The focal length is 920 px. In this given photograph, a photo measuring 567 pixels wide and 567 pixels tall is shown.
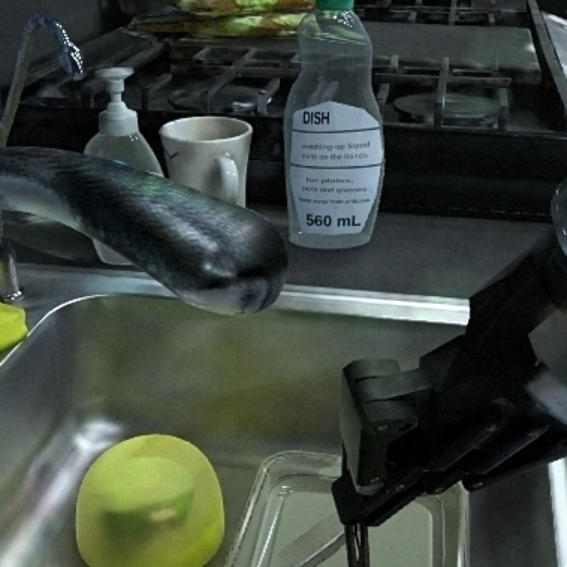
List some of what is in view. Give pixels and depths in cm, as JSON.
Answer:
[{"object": "clear dish soap bottle", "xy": [320, 99], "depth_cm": 75.8}, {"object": "tap spout", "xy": [162, 222], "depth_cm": 35.9}]

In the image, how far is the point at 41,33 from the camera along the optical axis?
3.317 feet

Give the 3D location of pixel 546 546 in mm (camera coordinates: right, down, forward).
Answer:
(142, 142, 500)

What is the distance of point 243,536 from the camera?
2.051 feet

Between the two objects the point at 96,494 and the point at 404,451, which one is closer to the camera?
the point at 404,451

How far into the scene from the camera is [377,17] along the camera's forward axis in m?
1.552

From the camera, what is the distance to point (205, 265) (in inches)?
13.68

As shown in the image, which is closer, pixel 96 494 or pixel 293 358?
pixel 96 494

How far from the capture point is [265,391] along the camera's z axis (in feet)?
2.460

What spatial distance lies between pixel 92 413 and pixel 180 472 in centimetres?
15.7

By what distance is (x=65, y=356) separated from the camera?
0.737m

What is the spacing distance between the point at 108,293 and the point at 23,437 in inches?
5.05

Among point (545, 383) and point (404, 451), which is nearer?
point (545, 383)

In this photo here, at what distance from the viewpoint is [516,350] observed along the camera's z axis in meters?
0.323

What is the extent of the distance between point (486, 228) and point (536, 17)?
60.3cm

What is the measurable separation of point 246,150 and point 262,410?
244 millimetres

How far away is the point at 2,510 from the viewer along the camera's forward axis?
0.659 meters

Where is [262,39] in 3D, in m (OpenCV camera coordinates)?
(-0.027, -0.313, 1.177)
